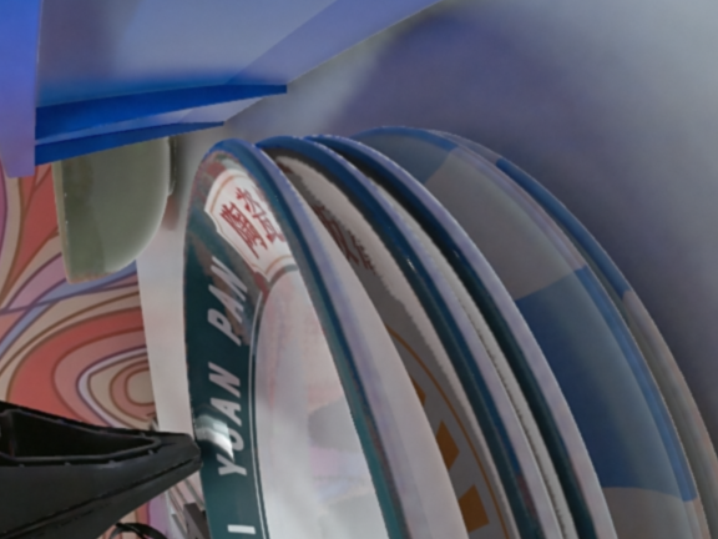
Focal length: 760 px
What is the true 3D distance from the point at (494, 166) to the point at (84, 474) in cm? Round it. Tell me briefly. About 15 cm, straight-line.
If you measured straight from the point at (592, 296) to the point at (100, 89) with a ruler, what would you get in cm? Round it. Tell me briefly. Looks like 17 cm.
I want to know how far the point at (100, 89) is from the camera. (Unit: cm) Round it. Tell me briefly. Depth: 21 cm.
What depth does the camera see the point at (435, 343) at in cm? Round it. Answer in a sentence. I'd say 12 cm.
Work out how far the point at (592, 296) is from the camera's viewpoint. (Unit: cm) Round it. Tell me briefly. About 10 cm from the camera.
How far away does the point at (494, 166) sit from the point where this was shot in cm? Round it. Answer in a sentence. It's roughly 12 cm from the lens.
